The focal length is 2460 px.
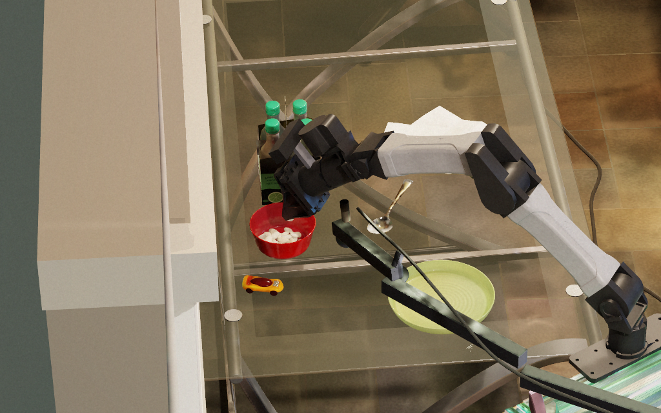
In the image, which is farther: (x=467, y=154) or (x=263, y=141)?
(x=263, y=141)

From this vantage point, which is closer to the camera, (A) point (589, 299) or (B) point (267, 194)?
(A) point (589, 299)

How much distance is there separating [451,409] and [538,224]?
0.398 meters

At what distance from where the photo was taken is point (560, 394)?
3.538 meters

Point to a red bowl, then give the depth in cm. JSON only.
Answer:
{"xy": [257, 221], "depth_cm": 441.1}

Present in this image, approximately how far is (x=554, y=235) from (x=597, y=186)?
1699 mm

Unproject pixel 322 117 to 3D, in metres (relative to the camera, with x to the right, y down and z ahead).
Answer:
(-0.014, -0.153, 4.209)

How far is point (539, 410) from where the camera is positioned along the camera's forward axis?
3.959m

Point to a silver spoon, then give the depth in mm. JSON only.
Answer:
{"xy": [386, 222], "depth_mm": 4446}

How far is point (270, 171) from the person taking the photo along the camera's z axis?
4.445m

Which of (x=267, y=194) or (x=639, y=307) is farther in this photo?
(x=267, y=194)

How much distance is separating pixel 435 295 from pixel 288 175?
0.331m

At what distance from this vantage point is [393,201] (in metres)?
4.482

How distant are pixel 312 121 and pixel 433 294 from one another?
0.371 meters

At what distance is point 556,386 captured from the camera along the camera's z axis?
3.575 m

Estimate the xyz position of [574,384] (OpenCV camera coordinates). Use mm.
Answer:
(353, 259, 3572)

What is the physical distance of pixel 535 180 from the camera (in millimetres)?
4068

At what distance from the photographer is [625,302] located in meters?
4.055

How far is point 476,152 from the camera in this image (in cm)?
400.9
